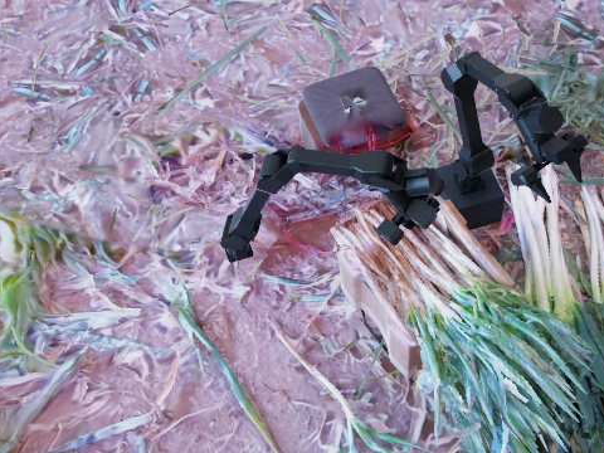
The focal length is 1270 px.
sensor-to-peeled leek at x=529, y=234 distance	10.6 feet
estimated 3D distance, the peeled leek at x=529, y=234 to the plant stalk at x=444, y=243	1.3 feet
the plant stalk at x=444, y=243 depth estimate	9.6 feet
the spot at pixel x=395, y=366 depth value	9.8 feet
